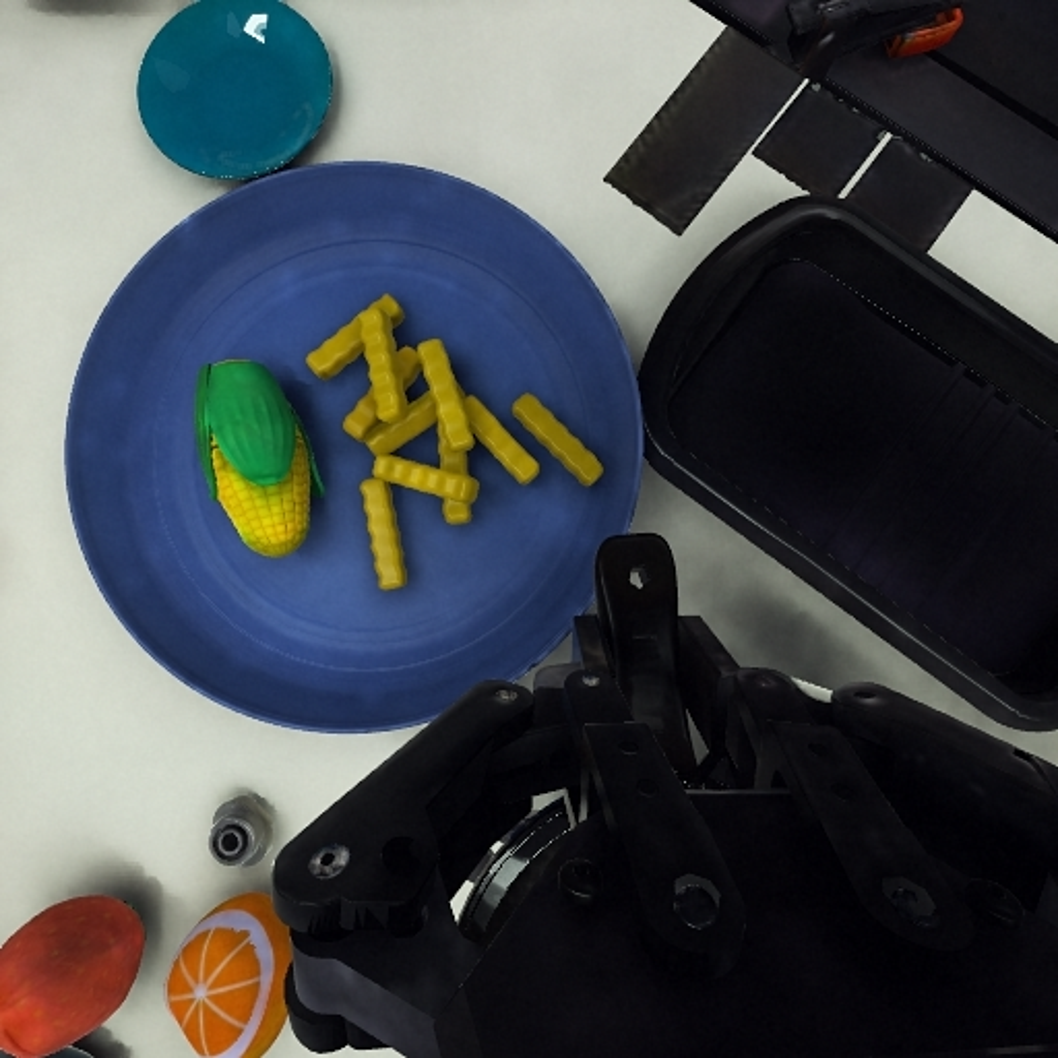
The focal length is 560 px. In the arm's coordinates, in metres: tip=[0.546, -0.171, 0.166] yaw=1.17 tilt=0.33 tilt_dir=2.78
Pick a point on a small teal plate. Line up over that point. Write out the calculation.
Small teal plate: at (193, 73)
Where the gripper would land: (599, 613)
Offset right in the image ≈ -0.210 m
Offset up in the image ≈ 0.275 m
Image right, in the arm's axes = (cos(yaw), sin(yaw)) = (cos(1.17), sin(1.17)) = (0.390, 0.921)
Image up, in the arm's axes = (-sin(yaw), cos(yaw)) = (-0.921, 0.390)
Move = offset right · image right + offset up · image up = -0.210 · (0.390, 0.921) + 0.275 · (-0.921, 0.390) = (-0.335, -0.086) m
Target = tip + move = (0.546, -0.171) + (-0.335, -0.086) = (0.211, -0.257) m
Length of the move = √((-0.335)² + (-0.086)²) = 0.346 m
Lined up before moving (within 0.02 m)? 0.346 ≥ 0.02, so no
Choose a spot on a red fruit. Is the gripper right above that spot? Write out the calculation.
Red fruit: at (63, 966)
Where the gripper would land: (599, 613)
Offset right in the image ≈ -0.215 m
Offset up in the image ≈ -0.137 m
Image right, in the arm's axes = (cos(yaw), sin(yaw)) = (cos(1.17), sin(1.17)) = (0.390, 0.921)
Image up, in the arm's axes = (-sin(yaw), cos(yaw)) = (-0.921, 0.390)
Move = offset right · image right + offset up · image up = -0.215 · (0.390, 0.921) + (-0.137) · (-0.921, 0.390) = (0.042, -0.251) m
Target = tip + move = (0.546, -0.171) + (0.042, -0.251) = (0.588, -0.422) m
Length of the move = √(0.042² + (-0.251)²) = 0.254 m
Lined up (within 0.02 m)? 0.254 ≥ 0.02, so no
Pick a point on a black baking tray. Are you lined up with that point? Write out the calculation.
Black baking tray: at (897, 387)
Where the gripper would land: (599, 613)
Offset right in the image ≈ 0.146 m
Offset up in the image ≈ 0.112 m
Image right, in the arm's axes = (cos(yaw), sin(yaw)) = (cos(1.17), sin(1.17)) = (0.390, 0.921)
Image up, in the arm's axes = (-sin(yaw), cos(yaw)) = (-0.921, 0.390)
Move = offset right · image right + offset up · image up = 0.146 · (0.390, 0.921) + 0.112 · (-0.921, 0.390) = (-0.046, 0.178) m
Target = tip + move = (0.546, -0.171) + (-0.046, 0.178) = (0.500, 0.007) m
Length of the move = √((-0.046)² + 0.178²) = 0.184 m
Lined up (within 0.02 m)? 0.184 ≥ 0.02, so no
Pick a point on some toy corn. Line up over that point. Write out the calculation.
Toy corn: at (230, 401)
Where the gripper would land: (599, 613)
Offset right in the image ≈ -0.156 m
Offset up in the image ≈ 0.088 m
Image right, in the arm's axes = (cos(yaw), sin(yaw)) = (cos(1.17), sin(1.17)) = (0.390, 0.921)
Image up, in the arm's axes = (-sin(yaw), cos(yaw)) = (-0.921, 0.390)
Move = offset right · image right + offset up · image up = -0.156 · (0.390, 0.921) + 0.088 · (-0.921, 0.390) = (-0.142, -0.109) m
Target = tip + move = (0.546, -0.171) + (-0.142, -0.109) = (0.404, -0.280) m
Length of the move = √((-0.142)² + (-0.109)²) = 0.179 m
Lined up before moving (within 0.02 m)? 0.179 ≥ 0.02, so no
